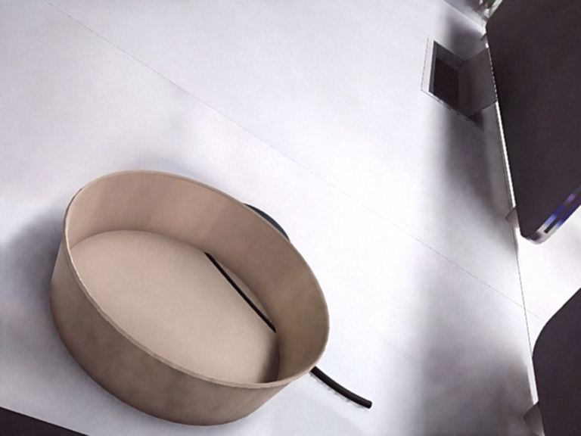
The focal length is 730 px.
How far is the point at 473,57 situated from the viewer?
153.8cm

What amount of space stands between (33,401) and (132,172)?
0.17 m

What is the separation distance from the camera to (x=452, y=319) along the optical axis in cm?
68.6

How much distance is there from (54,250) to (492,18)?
163.8 centimetres

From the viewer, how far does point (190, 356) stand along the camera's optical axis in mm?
463

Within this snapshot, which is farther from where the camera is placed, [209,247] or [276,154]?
[276,154]

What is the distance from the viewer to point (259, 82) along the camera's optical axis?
87.4 cm

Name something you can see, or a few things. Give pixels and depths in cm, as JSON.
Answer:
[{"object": "cable hatch lid", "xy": [476, 98], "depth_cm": 129.3}, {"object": "paper bowl", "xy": [113, 272], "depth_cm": 48.4}]

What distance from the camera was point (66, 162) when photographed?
555 millimetres

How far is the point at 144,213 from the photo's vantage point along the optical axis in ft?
1.72

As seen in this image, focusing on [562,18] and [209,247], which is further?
[562,18]

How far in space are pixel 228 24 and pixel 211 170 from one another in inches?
14.77

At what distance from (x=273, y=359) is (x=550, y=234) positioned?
1.581 ft

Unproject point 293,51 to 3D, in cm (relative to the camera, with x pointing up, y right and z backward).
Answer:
(23.4, 0.5, -102.4)

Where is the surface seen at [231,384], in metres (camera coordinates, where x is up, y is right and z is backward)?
(-0.090, -0.032, -0.393)

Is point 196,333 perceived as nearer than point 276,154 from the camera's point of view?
Yes

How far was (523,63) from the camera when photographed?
4.405 ft

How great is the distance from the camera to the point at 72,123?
598mm
